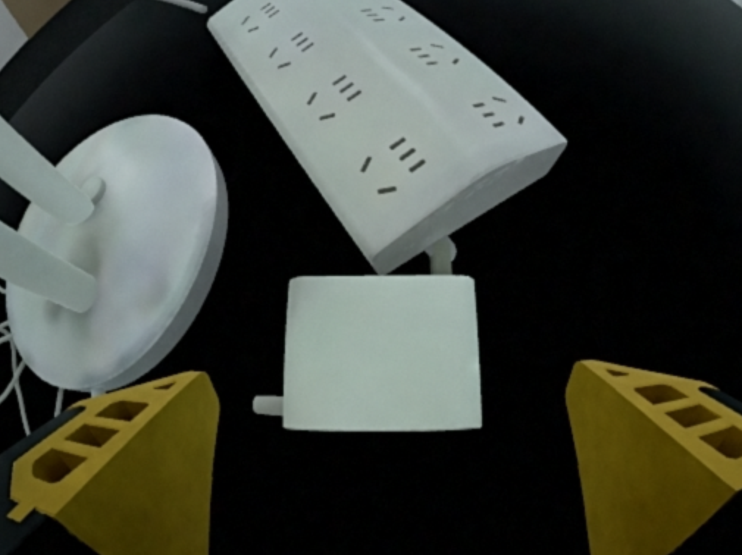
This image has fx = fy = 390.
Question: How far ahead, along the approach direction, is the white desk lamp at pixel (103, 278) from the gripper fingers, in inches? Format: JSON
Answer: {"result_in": 2.3}

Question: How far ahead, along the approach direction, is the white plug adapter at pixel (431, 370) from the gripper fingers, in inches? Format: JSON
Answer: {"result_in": 0.8}

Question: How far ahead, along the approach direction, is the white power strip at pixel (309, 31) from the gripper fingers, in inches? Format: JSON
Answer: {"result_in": 5.4}

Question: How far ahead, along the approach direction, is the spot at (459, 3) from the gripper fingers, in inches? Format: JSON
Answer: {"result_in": 9.1}

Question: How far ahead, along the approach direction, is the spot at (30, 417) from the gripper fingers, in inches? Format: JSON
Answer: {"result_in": 0.6}

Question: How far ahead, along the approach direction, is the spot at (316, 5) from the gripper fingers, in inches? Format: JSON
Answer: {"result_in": 6.0}

